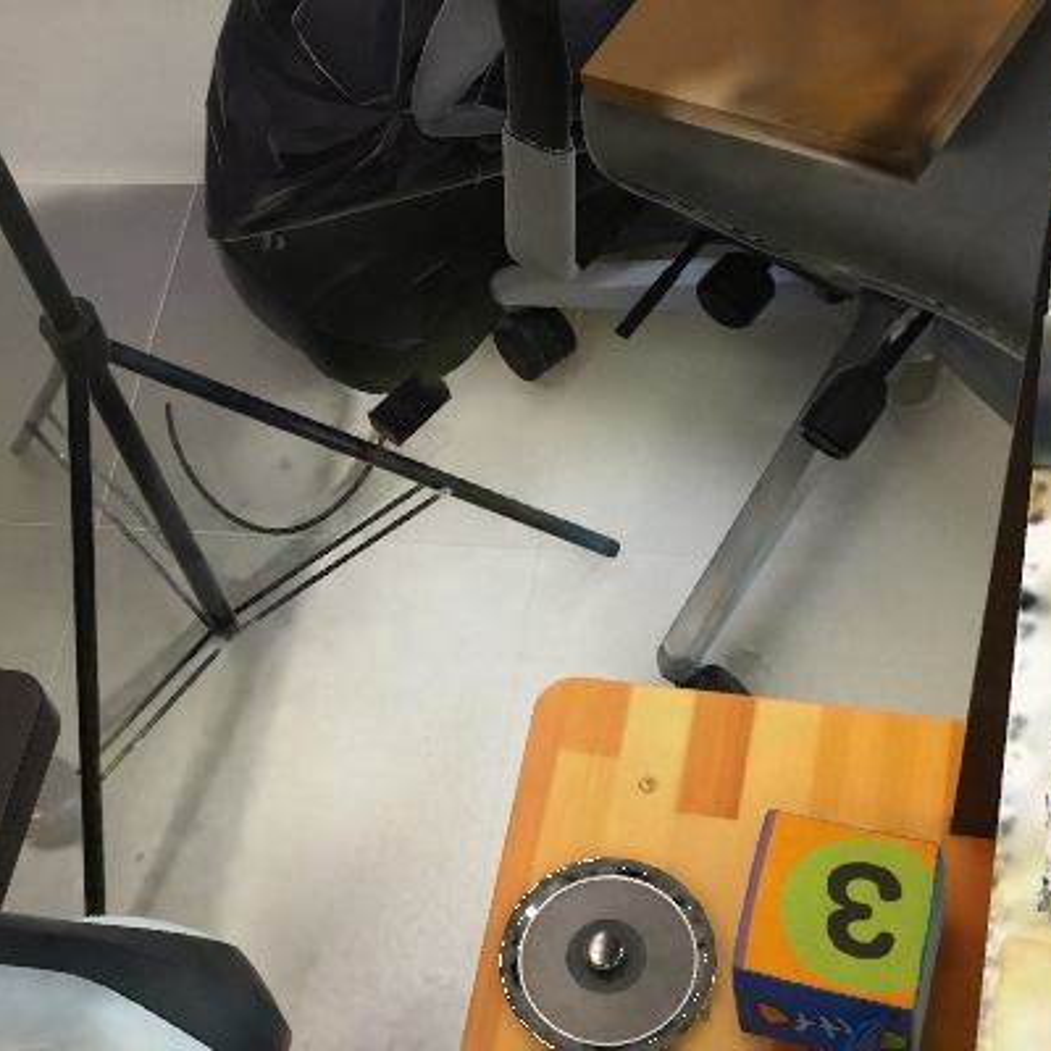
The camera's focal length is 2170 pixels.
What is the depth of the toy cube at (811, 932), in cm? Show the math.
Physical span ~ 8.2 cm
Edges: (741, 918), (935, 957)
Apparent span = sqrt((935 - 741)**2 + (957 - 918)**2) = 198 px
Depth = focal length * physical span / apparent span = 2170 * 8.2 / 198 = 89.9 cm
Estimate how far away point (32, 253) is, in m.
1.377
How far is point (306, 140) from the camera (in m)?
1.595
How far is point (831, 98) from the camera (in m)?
1.280
